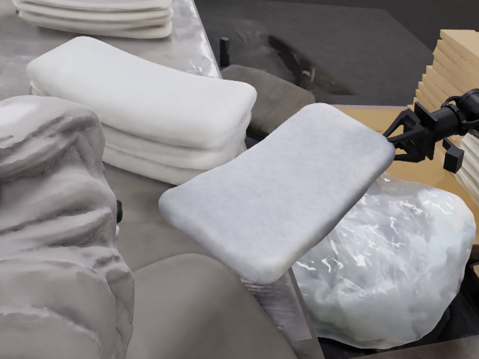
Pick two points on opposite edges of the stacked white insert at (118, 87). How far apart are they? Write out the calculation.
Physical size ≈ 45.7 cm
Opposite edges: (30, 61), (242, 124)
Size in the image = √((242 - 30)² + (124 - 61)²) = 221 px
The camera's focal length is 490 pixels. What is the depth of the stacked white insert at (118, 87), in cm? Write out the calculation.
Depth = focal length × physical size / size in the image = 490 × 45.7 / 221 = 101.3 cm
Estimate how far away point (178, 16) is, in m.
1.780
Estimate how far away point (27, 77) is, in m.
0.998
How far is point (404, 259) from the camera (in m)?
1.565
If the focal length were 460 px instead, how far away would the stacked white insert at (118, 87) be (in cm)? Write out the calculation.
Depth = focal length × physical size / size in the image = 460 × 45.7 / 221 = 95.1 cm
